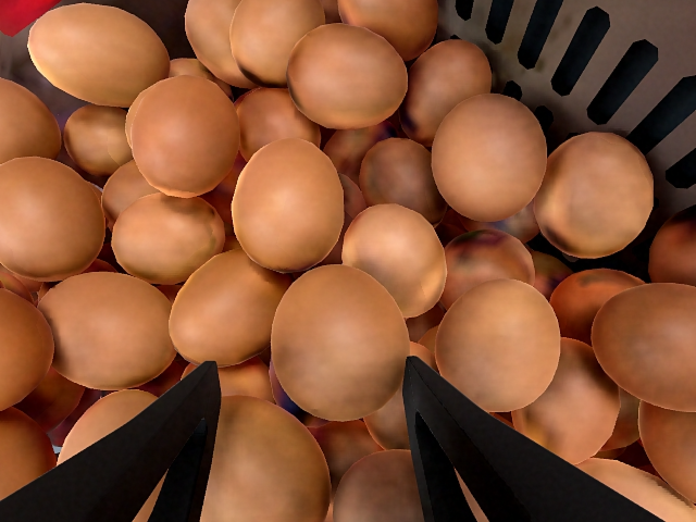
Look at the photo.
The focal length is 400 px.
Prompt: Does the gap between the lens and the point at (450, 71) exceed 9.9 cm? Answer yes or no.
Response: yes

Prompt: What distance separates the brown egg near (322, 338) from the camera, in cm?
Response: 10.7

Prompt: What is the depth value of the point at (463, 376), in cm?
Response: 12.3

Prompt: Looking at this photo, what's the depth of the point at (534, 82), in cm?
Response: 17.1

